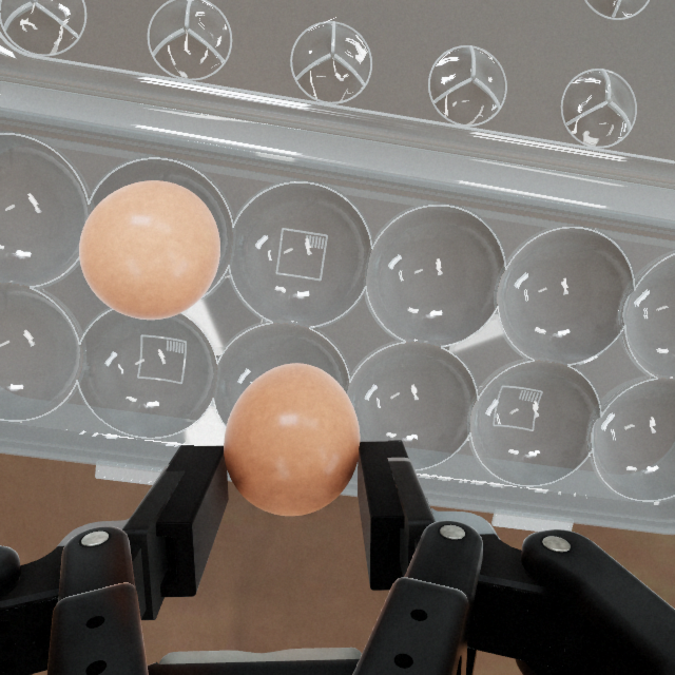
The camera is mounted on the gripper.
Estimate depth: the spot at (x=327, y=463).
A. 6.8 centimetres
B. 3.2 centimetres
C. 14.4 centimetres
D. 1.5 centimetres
C
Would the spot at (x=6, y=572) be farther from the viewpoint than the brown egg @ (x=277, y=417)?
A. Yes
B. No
B
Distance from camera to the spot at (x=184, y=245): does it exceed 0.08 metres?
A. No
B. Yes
B
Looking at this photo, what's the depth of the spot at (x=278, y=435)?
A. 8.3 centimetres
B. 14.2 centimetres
B
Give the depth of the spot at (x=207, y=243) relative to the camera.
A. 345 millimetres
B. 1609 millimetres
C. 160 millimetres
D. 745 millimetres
C
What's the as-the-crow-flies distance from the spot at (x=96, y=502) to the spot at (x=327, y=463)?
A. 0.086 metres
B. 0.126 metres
B
